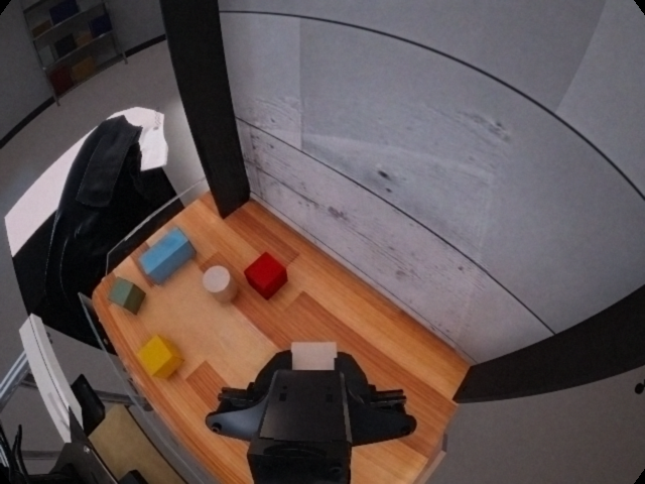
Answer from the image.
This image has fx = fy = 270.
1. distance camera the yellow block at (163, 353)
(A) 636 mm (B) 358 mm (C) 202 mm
C
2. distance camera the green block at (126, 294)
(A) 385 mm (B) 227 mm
B
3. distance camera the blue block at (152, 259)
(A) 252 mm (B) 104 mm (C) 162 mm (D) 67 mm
A
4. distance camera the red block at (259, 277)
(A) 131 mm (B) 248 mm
B
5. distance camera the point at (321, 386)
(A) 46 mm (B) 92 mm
B
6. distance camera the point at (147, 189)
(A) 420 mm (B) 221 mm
A
